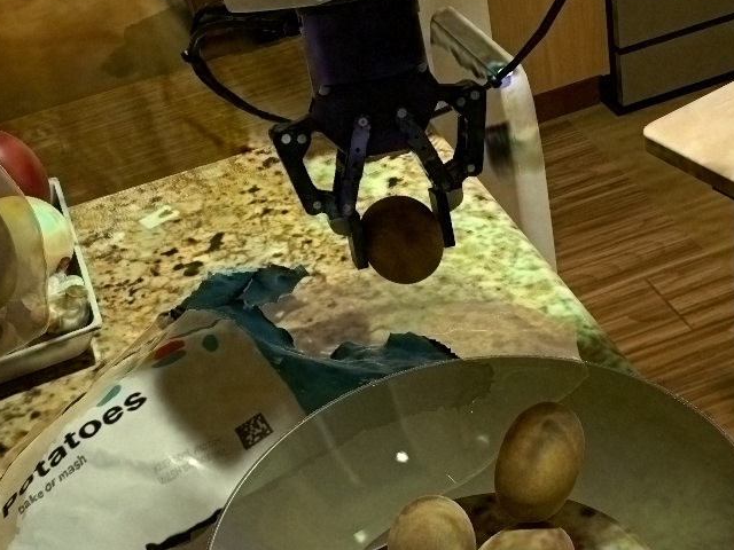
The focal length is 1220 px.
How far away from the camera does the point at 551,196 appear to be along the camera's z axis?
275.0 cm

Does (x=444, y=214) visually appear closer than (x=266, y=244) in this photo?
Yes

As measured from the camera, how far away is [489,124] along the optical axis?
2.094 metres

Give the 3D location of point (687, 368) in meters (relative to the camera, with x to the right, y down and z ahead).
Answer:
(0.582, 0.170, 2.203)

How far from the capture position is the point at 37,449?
79.7 centimetres

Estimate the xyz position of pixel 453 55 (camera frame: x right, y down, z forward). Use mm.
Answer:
(152, -384, 2158)

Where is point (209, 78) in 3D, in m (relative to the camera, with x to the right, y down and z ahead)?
(-0.108, -0.134, 0.844)

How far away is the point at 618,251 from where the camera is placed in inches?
99.73

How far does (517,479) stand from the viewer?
2.257 ft

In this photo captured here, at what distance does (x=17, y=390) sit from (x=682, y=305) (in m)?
1.637

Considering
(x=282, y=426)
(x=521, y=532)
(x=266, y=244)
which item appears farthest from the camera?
(x=266, y=244)

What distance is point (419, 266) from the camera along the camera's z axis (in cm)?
77.9

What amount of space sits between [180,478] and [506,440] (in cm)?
20.2

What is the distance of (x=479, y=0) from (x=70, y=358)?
6.045ft

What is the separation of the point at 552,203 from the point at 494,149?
25.55 inches

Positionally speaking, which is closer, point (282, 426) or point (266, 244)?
point (282, 426)

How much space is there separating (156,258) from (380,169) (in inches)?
8.87

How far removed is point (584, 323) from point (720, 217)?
1759 millimetres

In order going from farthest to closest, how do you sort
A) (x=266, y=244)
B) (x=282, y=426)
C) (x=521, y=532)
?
1. (x=266, y=244)
2. (x=282, y=426)
3. (x=521, y=532)

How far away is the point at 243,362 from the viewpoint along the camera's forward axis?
2.604ft

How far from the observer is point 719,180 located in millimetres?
1181

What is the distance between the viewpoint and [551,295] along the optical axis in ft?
3.119
